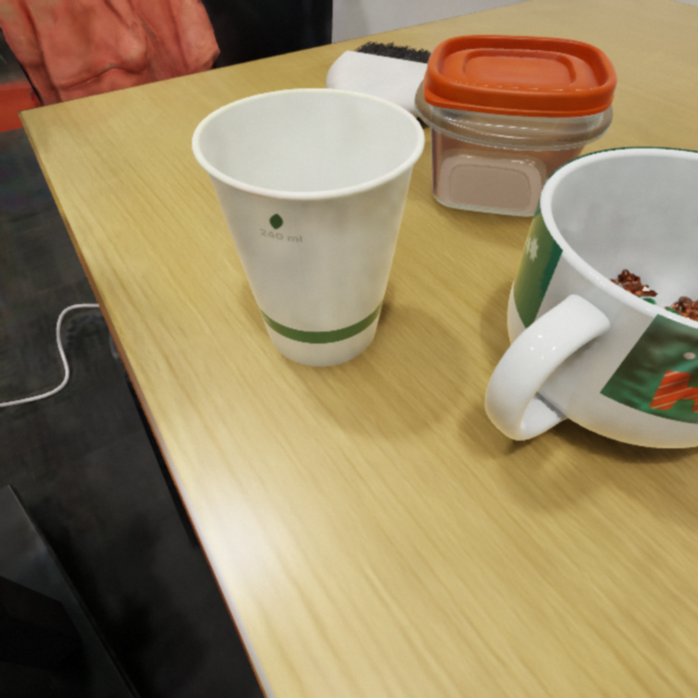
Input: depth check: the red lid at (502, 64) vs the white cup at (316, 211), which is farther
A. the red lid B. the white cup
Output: A
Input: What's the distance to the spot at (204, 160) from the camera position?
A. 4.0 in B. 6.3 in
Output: B
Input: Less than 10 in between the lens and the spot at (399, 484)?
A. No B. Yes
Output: B
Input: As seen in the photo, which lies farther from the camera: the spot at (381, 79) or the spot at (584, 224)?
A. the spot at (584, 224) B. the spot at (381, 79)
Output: B
